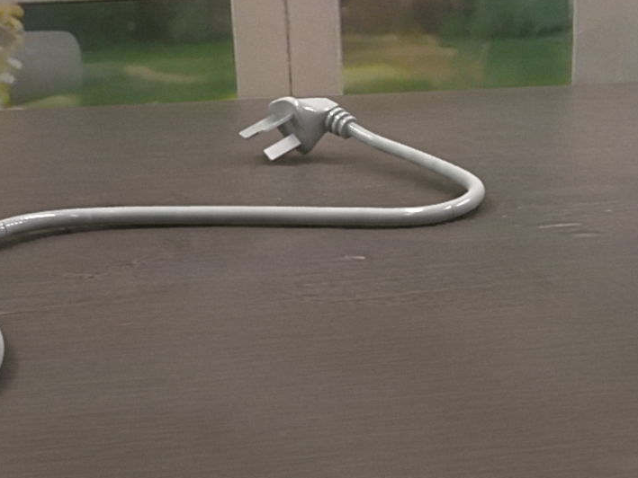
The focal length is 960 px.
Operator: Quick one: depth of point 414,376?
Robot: Depth: 9 in.
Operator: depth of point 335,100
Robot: 27 in, roughly.
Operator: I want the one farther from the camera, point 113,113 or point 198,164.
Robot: Point 113,113 is more distant.
